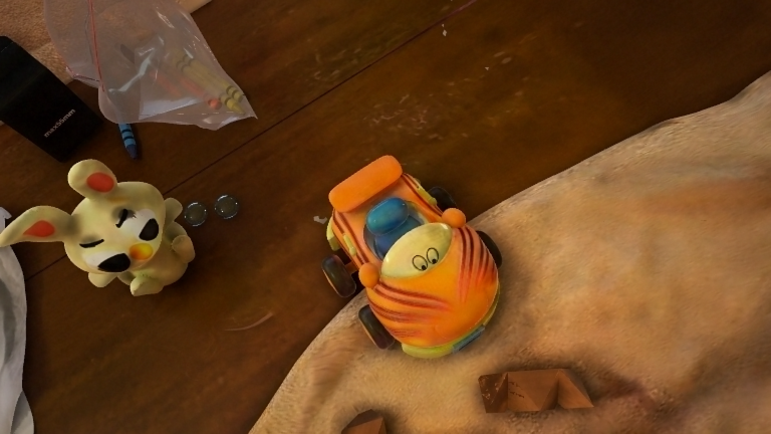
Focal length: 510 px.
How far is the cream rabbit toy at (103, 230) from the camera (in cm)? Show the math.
Physical span ≈ 5.4 cm
Opposite edges: (87, 271), (123, 182)
Apparent span = sqrt((123 - 87)^2 + (271 - 182)^2) = 96 px
Depth = focal length * physical span / apparent span = 510 * 5.4 / 96 = 28.7 cm
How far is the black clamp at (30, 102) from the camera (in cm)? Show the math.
Physical span ≈ 4.7 cm
Opposite edges: (10, 126), (55, 75)
Apparent span = sqrt((55 - 10)^2 + (126 - 75)^2) = 68 px
Depth = focal length * physical span / apparent span = 510 * 4.7 / 68 = 35.2 cm
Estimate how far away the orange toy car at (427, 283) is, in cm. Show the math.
Physical span ≈ 12.4 cm
Opposite edges: (349, 177), (470, 342)
Apparent span = sqrt((470 - 349)^2 + (342 - 177)^2) = 205 px
Depth = focal length * physical span / apparent span = 510 * 12.4 / 205 = 30.8 cm
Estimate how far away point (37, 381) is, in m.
0.340
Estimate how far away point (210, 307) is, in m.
0.352
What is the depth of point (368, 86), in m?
0.413
